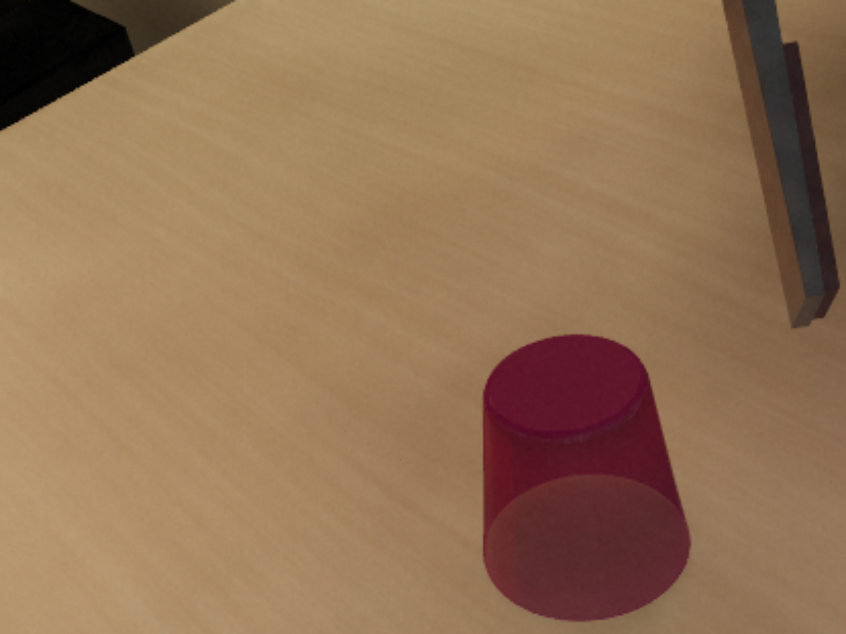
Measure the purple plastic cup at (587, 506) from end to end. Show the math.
Real span: about 10.3 cm
Edge pixels: (587, 334), (587, 621)
Span in the image = 621 - 334 = 287 px
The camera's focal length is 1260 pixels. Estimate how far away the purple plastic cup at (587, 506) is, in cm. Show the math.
Depth = focal length * real span / span in the image = 1260 * 10.3 / 287 = 45.2 cm
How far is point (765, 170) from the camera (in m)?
0.265
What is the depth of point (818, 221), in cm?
24.9
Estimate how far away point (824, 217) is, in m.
0.249
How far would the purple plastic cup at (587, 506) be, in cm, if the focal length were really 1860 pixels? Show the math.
Depth = focal length * real span / span in the image = 1860 * 10.3 / 287 = 66.8 cm
